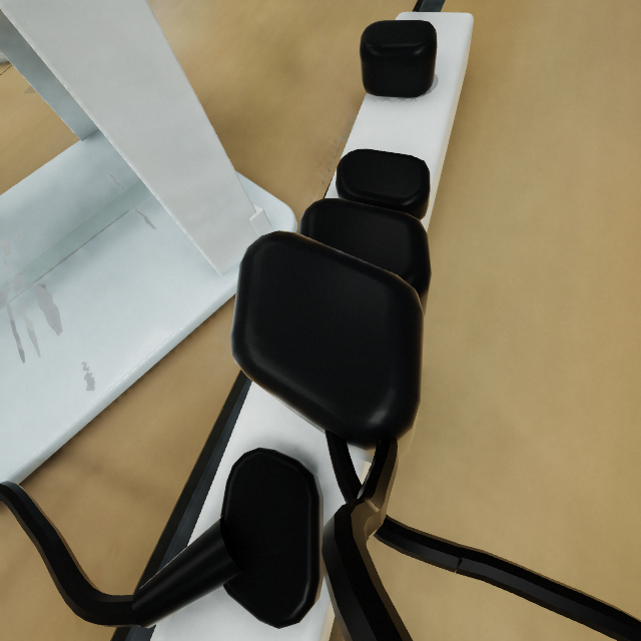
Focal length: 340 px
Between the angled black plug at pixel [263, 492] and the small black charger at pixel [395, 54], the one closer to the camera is the angled black plug.
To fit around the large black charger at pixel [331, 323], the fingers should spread 4.7cm.
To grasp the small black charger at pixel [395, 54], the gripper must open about 4.0cm.
